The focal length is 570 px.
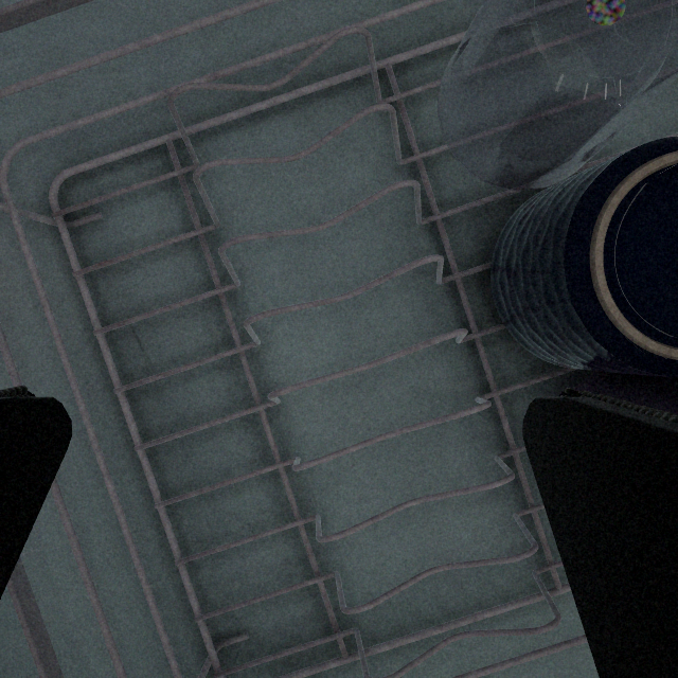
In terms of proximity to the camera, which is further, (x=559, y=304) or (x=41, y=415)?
(x=559, y=304)

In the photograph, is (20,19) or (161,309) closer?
(20,19)

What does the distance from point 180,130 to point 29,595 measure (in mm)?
185

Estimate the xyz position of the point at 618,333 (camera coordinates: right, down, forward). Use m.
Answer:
(0.093, -0.002, 0.189)

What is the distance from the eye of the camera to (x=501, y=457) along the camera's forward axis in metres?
0.279

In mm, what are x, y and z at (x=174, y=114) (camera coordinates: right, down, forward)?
(-66, -90, 228)

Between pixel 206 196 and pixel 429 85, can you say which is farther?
pixel 429 85

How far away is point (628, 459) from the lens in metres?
0.070

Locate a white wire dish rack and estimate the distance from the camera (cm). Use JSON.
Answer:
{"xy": [524, 601], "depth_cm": 28.5}

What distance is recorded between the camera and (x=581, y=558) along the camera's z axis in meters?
0.084

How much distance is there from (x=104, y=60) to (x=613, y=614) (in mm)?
232

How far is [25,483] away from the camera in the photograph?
93 millimetres

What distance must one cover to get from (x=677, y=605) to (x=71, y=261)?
283 mm

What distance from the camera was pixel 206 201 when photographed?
0.802ft

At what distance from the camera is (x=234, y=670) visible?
285 mm

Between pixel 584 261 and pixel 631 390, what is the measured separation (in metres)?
0.083

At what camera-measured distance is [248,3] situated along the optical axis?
0.210 meters

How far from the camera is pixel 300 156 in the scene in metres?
0.233
